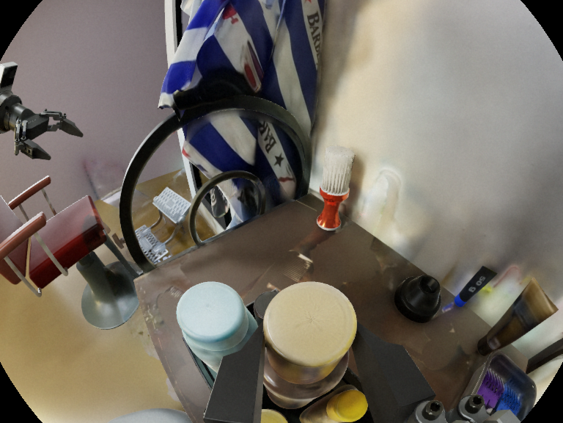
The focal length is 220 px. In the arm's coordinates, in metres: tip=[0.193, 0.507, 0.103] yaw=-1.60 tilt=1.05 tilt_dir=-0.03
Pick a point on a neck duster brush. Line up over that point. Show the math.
Neck duster brush: at (339, 187)
Where the gripper would land: (303, 335)
Offset right in the picture ≈ 0.084 m
Offset up in the picture ≈ 0.263 m
Picture right, in the arm's axes = (cos(yaw), sin(yaw)) = (cos(-1.60), sin(-1.60)) = (-0.029, -1.000)
Picture up, in the arm's axes = (-sin(yaw), cos(yaw)) = (1.000, -0.029)
Move = offset right × picture right + offset up × picture up = 0.084 × (-0.029, -1.000) + 0.263 × (1.000, -0.029) = (0.261, -0.092) m
Goal = tip + move = (0.193, 0.507) + (0.261, -0.092) = (0.454, 0.415) m
Length of the move = √(0.261² + (-0.092)²) = 0.277 m
Already lined up (within 0.02 m)? 0.277 ≥ 0.02, so no
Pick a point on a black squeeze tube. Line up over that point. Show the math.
Black squeeze tube: at (482, 274)
Where the gripper would land: (303, 335)
Offset right in the picture ≈ 0.285 m
Offset up in the picture ≈ 0.074 m
Picture right, in the arm's axes = (cos(yaw), sin(yaw)) = (cos(-1.60), sin(-1.60)) = (-0.029, -1.000)
Picture up, in the arm's axes = (-sin(yaw), cos(yaw)) = (1.000, -0.029)
Move = offset right × picture right + offset up × picture up = 0.285 × (-0.029, -1.000) + 0.074 × (1.000, -0.029) = (0.066, -0.287) m
Goal = tip + move = (0.193, 0.507) + (0.066, -0.287) = (0.259, 0.220) m
Length of the move = √(0.066² + (-0.287)²) = 0.294 m
Already lined up (within 0.02 m)? 0.294 ≥ 0.02, so no
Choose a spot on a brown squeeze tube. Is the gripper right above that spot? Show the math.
Brown squeeze tube: at (494, 337)
Where the gripper would land: (303, 335)
Offset right in the picture ≈ 0.286 m
Offset up in the picture ≈ -0.019 m
Picture right, in the arm's axes = (cos(yaw), sin(yaw)) = (cos(-1.60), sin(-1.60)) = (-0.029, -1.000)
Picture up, in the arm's axes = (-sin(yaw), cos(yaw)) = (1.000, -0.029)
Move = offset right × picture right + offset up × picture up = 0.286 × (-0.029, -1.000) + (-0.019) × (1.000, -0.029) = (-0.027, -0.285) m
Goal = tip + move = (0.193, 0.507) + (-0.027, -0.285) = (0.166, 0.222) m
Length of the move = √((-0.027)² + (-0.285)²) = 0.286 m
Lined up (within 0.02 m)? 0.286 ≥ 0.02, so no
